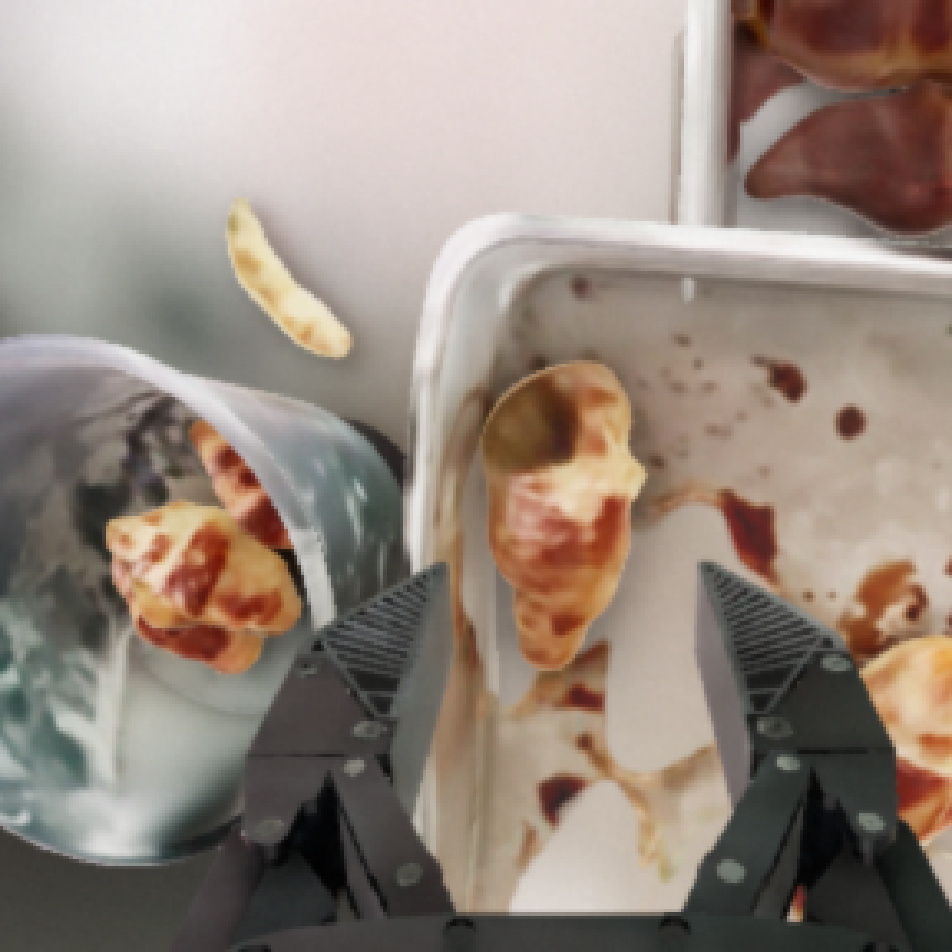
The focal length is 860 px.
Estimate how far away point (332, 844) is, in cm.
14.4
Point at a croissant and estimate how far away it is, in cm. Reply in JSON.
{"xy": [570, 421], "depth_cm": 24.5}
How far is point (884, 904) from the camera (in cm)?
12.3
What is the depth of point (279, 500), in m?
0.325
